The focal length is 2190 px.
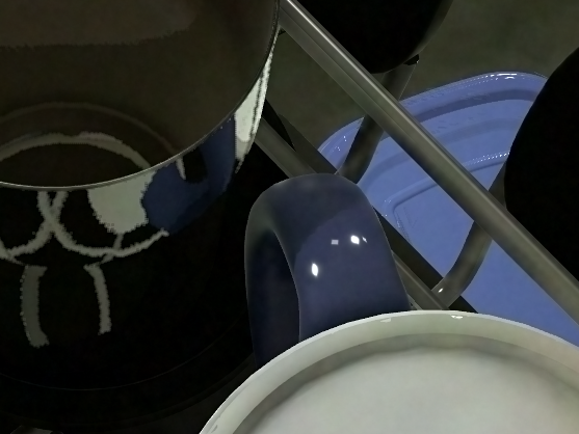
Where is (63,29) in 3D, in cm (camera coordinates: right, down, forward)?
(-4.1, -3.4, 40.0)

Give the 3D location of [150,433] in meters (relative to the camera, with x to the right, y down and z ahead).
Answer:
(-0.030, 0.046, 0.464)

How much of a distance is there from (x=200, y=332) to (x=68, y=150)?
0.045 metres

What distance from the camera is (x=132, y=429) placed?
0.464m

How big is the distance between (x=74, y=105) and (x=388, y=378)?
129mm

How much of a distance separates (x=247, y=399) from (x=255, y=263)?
0.216ft

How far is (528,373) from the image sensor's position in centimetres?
31.8

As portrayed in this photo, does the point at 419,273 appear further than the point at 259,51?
Yes

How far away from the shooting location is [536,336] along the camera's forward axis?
1.044 ft

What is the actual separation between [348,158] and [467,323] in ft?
0.374

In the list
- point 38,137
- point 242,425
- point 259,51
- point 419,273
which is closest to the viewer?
point 242,425

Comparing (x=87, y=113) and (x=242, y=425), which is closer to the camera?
(x=242, y=425)

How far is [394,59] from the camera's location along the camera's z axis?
1.312 ft

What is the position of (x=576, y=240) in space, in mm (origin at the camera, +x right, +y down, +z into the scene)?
(51, 4, 389)

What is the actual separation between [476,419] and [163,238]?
0.061 meters

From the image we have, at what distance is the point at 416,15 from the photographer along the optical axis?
388 millimetres

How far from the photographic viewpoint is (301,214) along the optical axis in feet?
1.102

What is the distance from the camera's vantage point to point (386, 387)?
0.316 meters

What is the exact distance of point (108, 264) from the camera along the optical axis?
0.346 meters

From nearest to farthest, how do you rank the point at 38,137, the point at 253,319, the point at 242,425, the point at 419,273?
the point at 242,425 < the point at 253,319 < the point at 38,137 < the point at 419,273

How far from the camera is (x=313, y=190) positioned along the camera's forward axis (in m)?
0.341

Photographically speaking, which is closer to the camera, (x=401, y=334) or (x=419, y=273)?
(x=401, y=334)

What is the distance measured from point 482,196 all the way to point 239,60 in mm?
48
